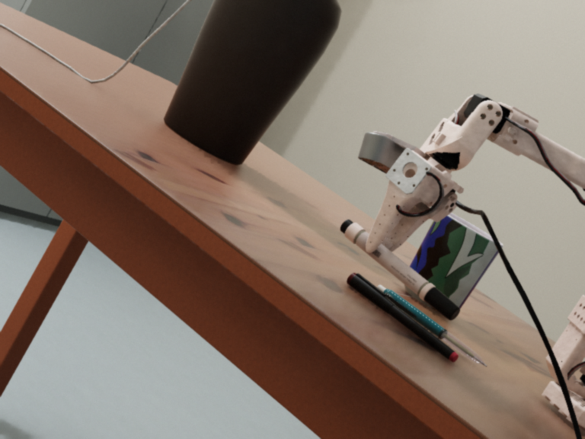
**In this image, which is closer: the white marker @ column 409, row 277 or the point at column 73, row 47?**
The white marker @ column 409, row 277

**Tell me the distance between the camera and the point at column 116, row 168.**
Approx. 1.01m

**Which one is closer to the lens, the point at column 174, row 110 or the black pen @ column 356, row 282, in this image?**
The black pen @ column 356, row 282

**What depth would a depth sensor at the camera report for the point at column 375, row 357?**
Approx. 0.84m

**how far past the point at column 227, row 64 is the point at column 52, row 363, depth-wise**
Approx. 1.13m

